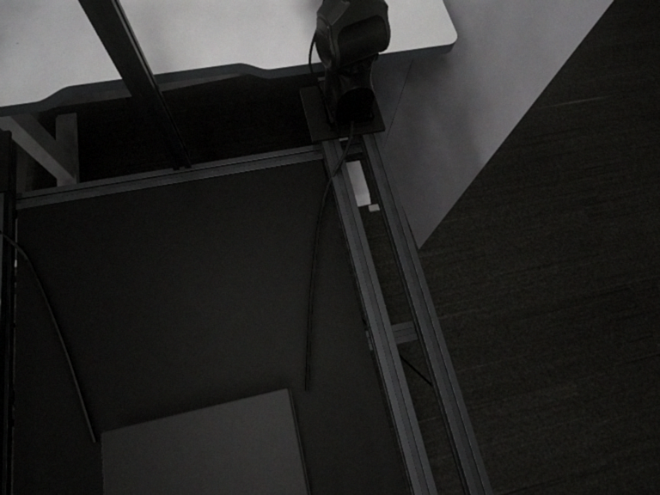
distance from camera to point 369,402 (meters)?
0.60
What's nearer the camera in this picture, point 512,135 or point 526,419?
point 526,419
Report the depth value at point 381,180. Report lengths in meters.
0.69
What is the distance between the camera and point 130,151 (meters)?
1.51
Can you tell how far point 625,438 is from the camera (meters)?
1.28
